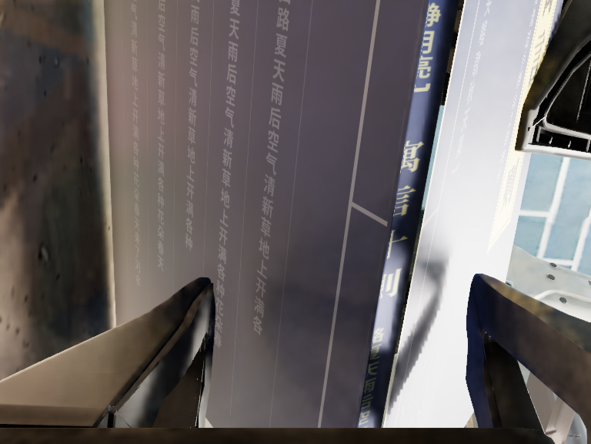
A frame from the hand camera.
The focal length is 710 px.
Q: How far must I push the gripper forward so the fingertips line up with the point at [482, 122] (cm)?
A: about 1.0 centimetres
Q: Tool tip moves 20 centimetres along its heading. Still short of the point at [118, 294] afterwards? True or false?
A: false
Q: The point at [574, 285] — how far ahead of the fingertips along the approach axis (cm)?
A: about 24.4 centimetres
